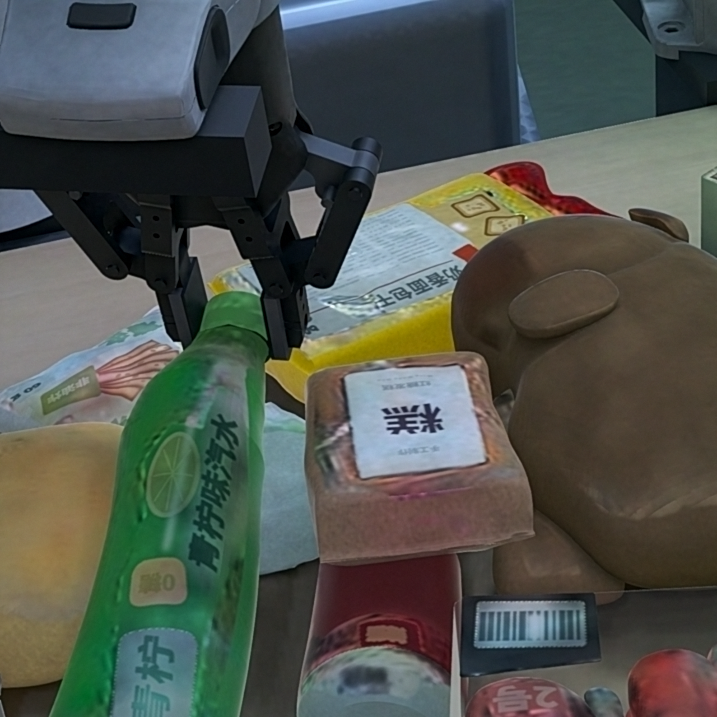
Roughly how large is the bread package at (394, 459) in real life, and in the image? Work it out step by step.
Actual size ≈ 7.6 cm
Edges: (304, 470), (511, 445)
Size in the image = sqrt((511 - 304)^2 + (470 - 445)^2) = 209 px
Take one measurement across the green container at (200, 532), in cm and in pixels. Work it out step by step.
Actual size ≈ 5.6 cm
Edges: (109, 515), (260, 544)
Size in the image = sqrt((260 - 109)^2 + (544 - 515)^2) = 154 px
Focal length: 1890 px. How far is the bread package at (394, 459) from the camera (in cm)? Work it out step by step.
Depth = focal length * actual size / size in the image = 1890 * 7.6 / 209 = 68.7 cm
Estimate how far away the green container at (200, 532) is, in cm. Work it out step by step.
Depth = focal length * actual size / size in the image = 1890 * 5.6 / 154 = 68.7 cm
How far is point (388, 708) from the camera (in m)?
0.646
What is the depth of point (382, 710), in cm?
64.6
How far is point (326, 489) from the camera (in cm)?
67.6
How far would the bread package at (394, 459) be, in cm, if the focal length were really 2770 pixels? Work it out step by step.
Depth = focal length * actual size / size in the image = 2770 * 7.6 / 209 = 100.7 cm
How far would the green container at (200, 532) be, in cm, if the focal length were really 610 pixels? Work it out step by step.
Depth = focal length * actual size / size in the image = 610 * 5.6 / 154 = 22.2 cm
